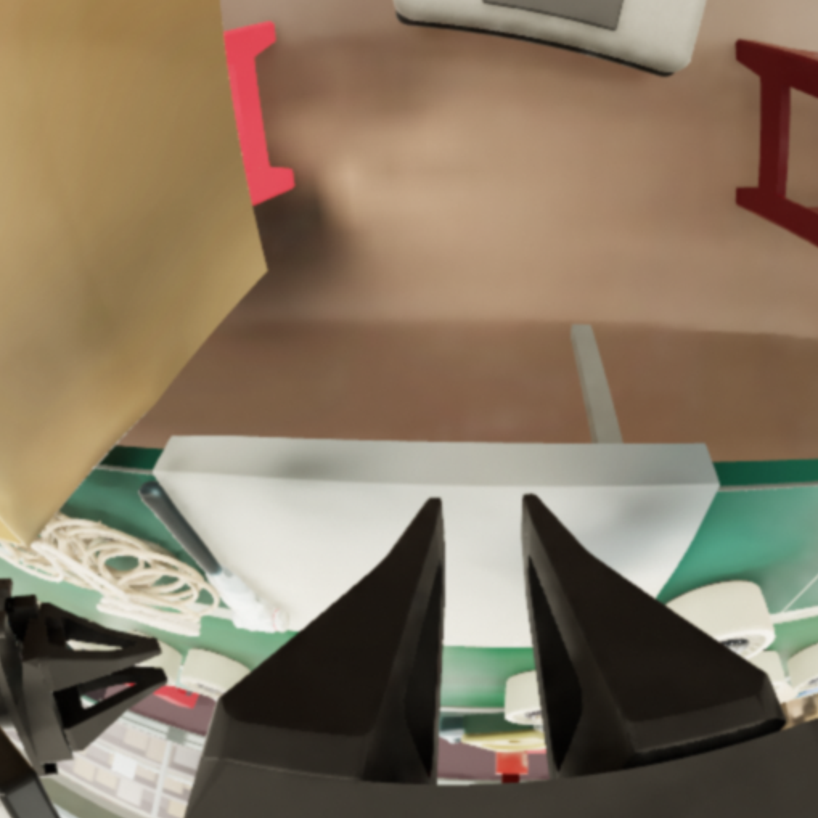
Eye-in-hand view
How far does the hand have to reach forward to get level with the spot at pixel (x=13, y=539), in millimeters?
100 millimeters
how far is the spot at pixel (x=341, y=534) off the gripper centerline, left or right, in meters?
0.120 meters left
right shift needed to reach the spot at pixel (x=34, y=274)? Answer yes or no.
No
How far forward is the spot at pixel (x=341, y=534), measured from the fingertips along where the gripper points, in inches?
8.6 inches
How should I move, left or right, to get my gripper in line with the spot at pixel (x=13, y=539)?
Left
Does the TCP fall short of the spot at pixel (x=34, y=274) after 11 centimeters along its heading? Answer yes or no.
Yes
